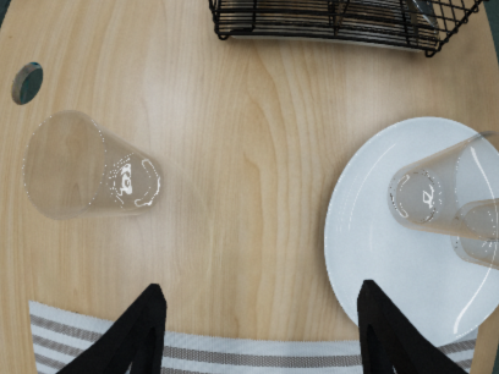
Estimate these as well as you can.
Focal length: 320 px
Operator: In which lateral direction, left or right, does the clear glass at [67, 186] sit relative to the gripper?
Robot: left
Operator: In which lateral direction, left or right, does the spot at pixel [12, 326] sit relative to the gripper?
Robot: left
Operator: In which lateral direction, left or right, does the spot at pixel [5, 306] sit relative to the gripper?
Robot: left
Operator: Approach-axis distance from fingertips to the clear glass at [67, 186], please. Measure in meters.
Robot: 0.092
